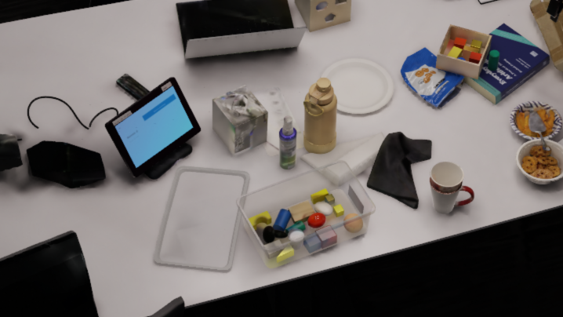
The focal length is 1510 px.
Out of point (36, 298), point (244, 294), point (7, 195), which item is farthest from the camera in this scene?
point (244, 294)

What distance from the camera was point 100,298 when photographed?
13.176ft

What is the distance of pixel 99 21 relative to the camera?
466.9cm

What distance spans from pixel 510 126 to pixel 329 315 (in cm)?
92.7

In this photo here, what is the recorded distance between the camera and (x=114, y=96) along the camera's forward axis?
14.668 ft

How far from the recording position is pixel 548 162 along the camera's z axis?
4.267m

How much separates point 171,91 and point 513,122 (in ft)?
3.257

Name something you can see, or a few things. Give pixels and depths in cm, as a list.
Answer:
- black tablet display (142,157): 422.2 cm
- black cloth (388,177): 424.1 cm
- tan water bottle (322,125): 421.7 cm
- blue book (498,85): 444.0 cm
- laptop (219,33): 461.6 cm
- black angular box (76,162): 421.9 cm

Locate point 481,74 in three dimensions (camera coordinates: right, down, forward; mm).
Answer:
(594, -248, 4466)

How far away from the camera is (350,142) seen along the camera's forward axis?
4.338 metres

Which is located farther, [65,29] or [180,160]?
[65,29]

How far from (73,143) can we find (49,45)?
0.408 metres

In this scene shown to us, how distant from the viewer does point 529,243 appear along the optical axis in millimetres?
5064

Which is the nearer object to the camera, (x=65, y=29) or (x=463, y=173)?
(x=463, y=173)

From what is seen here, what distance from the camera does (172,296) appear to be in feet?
13.188

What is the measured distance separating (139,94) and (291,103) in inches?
17.63

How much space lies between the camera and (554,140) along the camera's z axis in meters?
4.358

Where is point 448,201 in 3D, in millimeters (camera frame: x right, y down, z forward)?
(459, 117, 4131)
